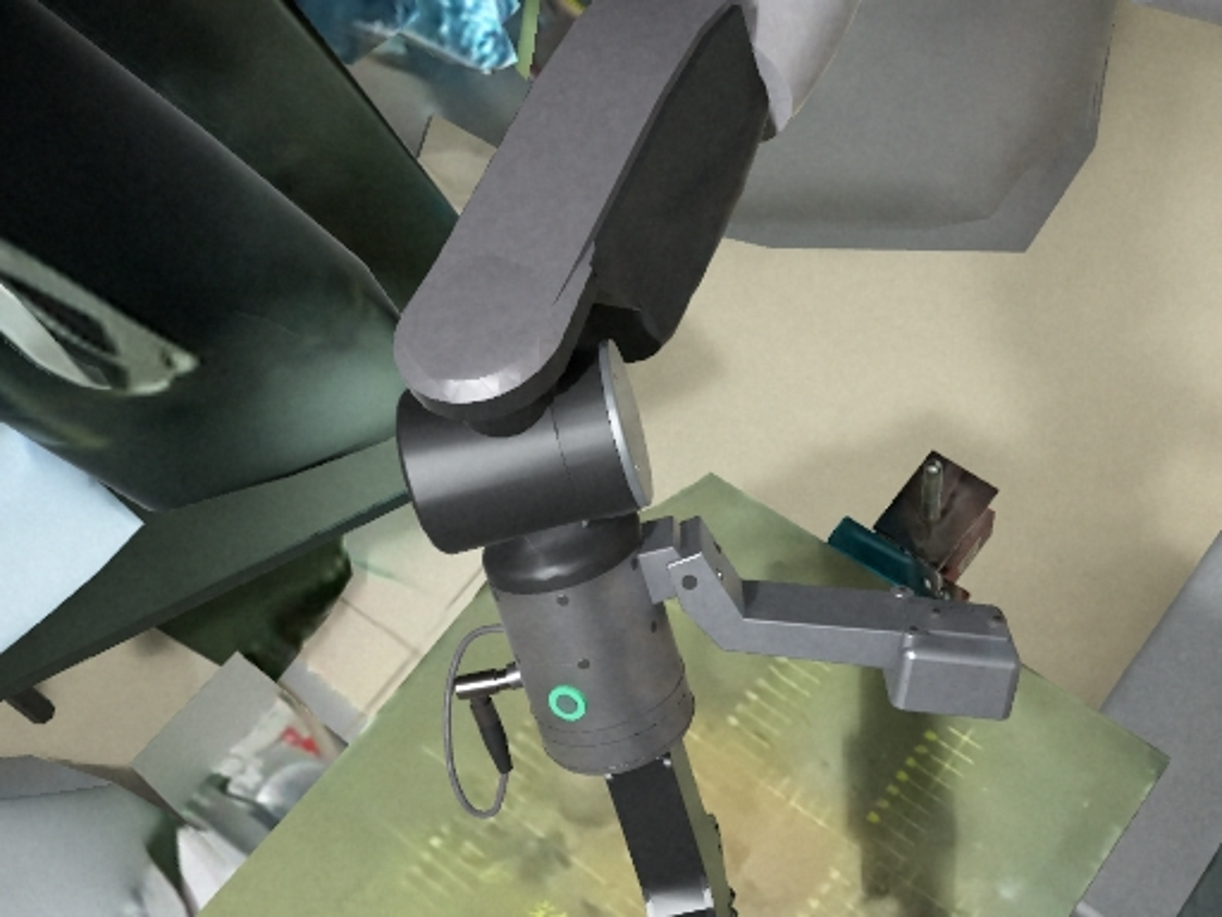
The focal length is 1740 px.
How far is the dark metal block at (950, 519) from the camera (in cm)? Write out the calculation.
Actual size ~ 6.5 cm
Opposite edges: (902, 488), (985, 543)
Size in the image = sqrt((985 - 902)**2 + (543 - 488)**2) = 100 px
Distance = focal length * actual size / size in the image = 1740 * 6.5 / 100 = 113.1 cm
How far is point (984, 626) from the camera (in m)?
0.616
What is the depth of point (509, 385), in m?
0.538
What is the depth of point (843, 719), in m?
1.010
